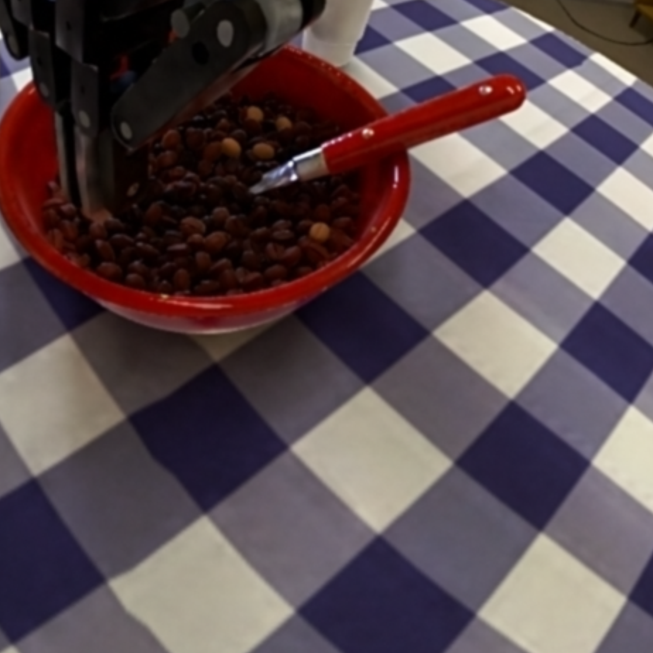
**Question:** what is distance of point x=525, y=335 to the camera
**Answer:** around 26.3 cm

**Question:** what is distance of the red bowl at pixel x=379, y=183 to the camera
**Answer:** around 23.8 cm

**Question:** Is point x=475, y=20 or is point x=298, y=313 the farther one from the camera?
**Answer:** point x=475, y=20

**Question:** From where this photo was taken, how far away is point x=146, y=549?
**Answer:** around 18.9 cm

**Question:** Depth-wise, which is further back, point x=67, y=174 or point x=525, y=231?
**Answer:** point x=525, y=231

